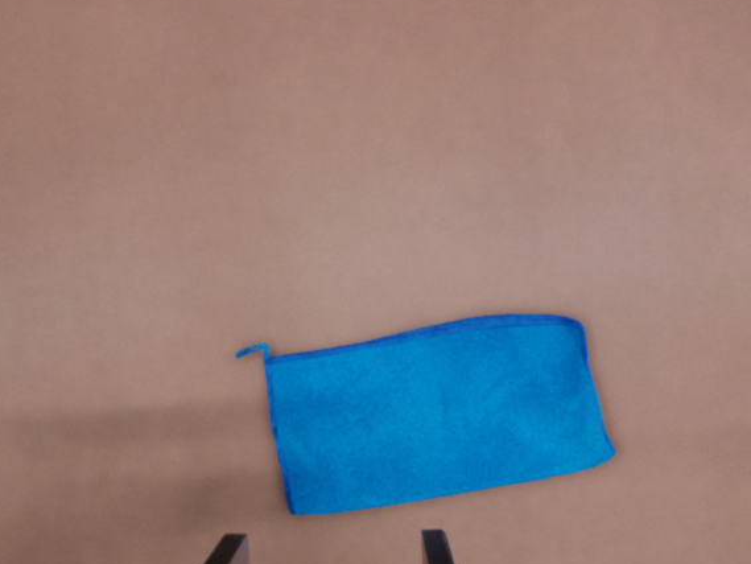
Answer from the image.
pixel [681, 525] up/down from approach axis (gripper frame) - down 11.2 centimetres
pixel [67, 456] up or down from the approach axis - down
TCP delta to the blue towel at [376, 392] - right 1.4 centimetres, up 1.0 centimetres, forward 28.7 centimetres
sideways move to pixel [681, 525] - right 29.3 centimetres
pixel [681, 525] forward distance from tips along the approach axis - 28.8 centimetres
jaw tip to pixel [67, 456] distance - 40.3 centimetres
